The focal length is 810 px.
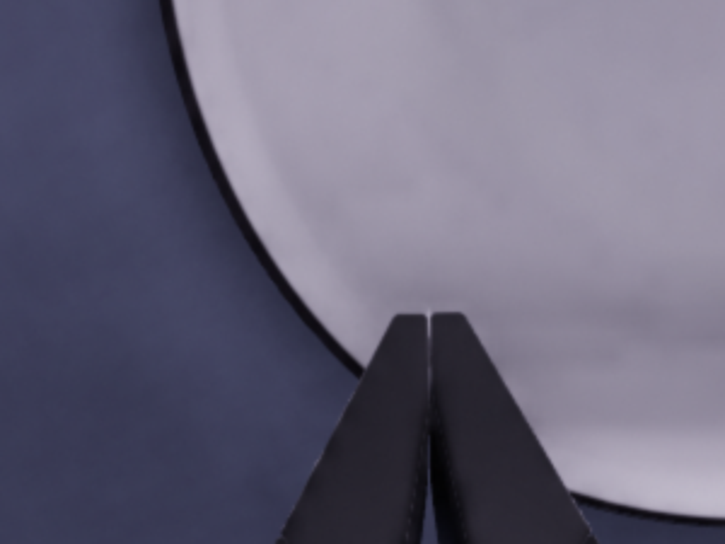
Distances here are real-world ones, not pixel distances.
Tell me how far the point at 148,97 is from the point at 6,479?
0.079 m

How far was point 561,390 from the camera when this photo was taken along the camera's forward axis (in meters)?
0.136

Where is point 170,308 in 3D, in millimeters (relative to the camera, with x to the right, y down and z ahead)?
(-35, 7, 152)

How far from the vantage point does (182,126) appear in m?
0.145

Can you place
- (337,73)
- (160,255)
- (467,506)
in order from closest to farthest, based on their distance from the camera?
(467,506), (337,73), (160,255)

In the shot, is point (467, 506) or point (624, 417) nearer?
point (467, 506)

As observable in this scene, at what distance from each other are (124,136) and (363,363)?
0.061m

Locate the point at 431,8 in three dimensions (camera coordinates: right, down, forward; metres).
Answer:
(0.011, -0.043, 0.133)

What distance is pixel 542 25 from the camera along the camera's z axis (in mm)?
133

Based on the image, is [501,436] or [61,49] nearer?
[501,436]

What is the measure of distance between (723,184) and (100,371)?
0.118 metres

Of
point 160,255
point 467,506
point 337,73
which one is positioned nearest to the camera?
point 467,506

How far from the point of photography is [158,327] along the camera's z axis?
0.153m

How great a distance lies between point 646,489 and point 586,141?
0.193ft

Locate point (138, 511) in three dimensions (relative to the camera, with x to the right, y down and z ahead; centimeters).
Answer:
(-4.4, 4.7, 16.1)

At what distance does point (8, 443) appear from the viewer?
159mm

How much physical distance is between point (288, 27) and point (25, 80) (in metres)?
0.050

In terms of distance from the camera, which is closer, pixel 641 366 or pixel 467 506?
pixel 467 506

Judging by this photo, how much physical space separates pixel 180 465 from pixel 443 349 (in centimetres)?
8.8

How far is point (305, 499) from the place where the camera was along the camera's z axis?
7.2 cm

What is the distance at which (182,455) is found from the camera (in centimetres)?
15.8

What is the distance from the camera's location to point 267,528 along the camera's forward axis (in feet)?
0.530

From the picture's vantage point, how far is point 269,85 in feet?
0.407
